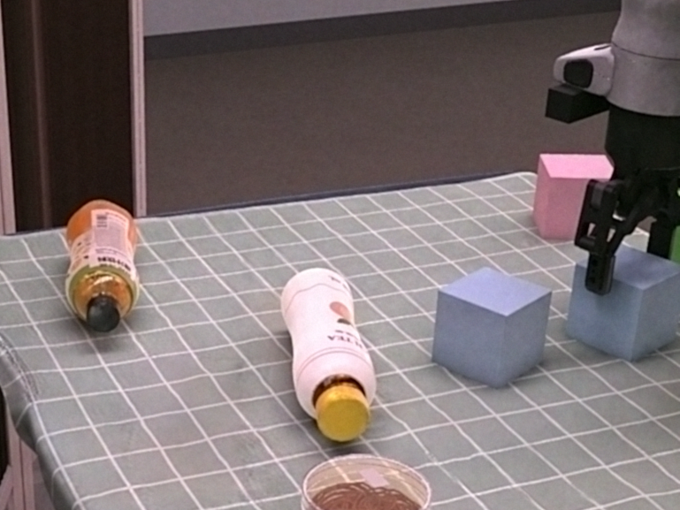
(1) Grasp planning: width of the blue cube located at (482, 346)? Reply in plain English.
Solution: roughly 9.7 centimeters
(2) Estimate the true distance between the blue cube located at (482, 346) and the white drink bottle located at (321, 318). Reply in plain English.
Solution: Around 13.8 centimeters.
